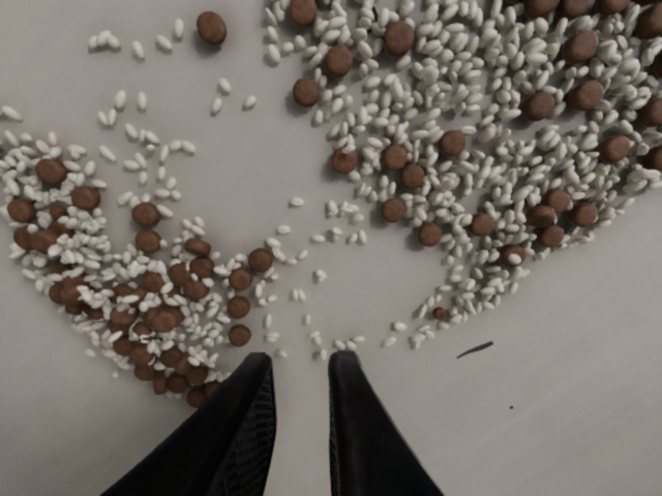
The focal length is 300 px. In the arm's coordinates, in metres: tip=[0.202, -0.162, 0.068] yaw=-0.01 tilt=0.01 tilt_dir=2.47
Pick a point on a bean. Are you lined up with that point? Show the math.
Bean: at (150, 242)
Where the gripper would land: (311, 320)
Error right in the image ~ -0.050 m
Error up in the image ~ 0.029 m
Image right, in the arm's axes = (cos(yaw), sin(yaw)) = (cos(-0.01), sin(-0.01)) = (1.000, -0.010)
Image up, in the arm's axes = (-sin(yaw), cos(yaw)) = (0.010, 1.000)
Move = error right * image right + error up * image up = -0.050 * (1.000, -0.010) + 0.029 * (0.010, 1.000) = (-0.050, 0.030) m
Target = tip + move = (0.202, -0.162) + (-0.050, 0.030) = (0.152, -0.132) m
Length of the move = sqrt((-0.050)**2 + 0.030**2) = 0.058 m
Lined up (within 0.02 m)? 0.058 >= 0.02, so no
